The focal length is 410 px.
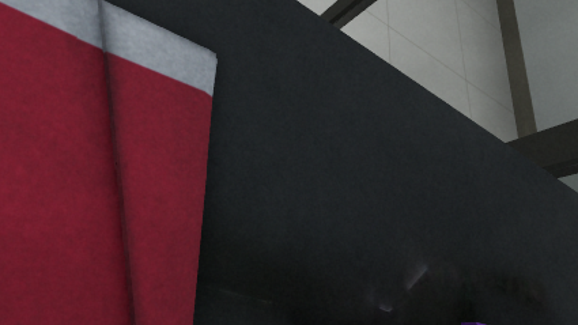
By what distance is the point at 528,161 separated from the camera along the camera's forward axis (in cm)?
47.5

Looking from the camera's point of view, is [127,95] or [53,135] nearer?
[53,135]

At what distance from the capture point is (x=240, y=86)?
0.242m

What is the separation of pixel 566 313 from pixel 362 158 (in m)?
0.280

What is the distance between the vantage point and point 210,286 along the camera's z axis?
0.187 metres

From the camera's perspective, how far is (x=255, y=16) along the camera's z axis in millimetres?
270

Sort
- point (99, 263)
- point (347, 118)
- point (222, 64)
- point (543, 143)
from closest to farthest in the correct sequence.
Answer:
1. point (99, 263)
2. point (222, 64)
3. point (347, 118)
4. point (543, 143)

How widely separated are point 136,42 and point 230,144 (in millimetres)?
70

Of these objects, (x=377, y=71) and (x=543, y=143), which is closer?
(x=377, y=71)

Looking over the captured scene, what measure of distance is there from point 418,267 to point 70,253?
23.0cm

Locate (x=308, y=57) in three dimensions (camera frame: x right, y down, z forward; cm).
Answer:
(1.0, -7.1, 29.1)

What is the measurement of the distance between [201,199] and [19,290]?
85 mm

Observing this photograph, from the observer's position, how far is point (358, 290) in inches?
9.87

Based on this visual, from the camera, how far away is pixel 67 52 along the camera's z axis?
17.3cm

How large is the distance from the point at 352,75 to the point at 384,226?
0.113 metres

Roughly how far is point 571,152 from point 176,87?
0.616 metres

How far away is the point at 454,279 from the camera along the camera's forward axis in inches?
12.57

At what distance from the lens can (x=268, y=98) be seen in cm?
25.4

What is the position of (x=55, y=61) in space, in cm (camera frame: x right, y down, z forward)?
(-10.2, -4.4, 16.8)

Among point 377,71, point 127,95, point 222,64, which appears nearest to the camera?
point 127,95

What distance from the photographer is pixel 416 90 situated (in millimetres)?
372

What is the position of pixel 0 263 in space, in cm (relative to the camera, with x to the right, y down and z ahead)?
(-10.3, 3.6, 13.1)
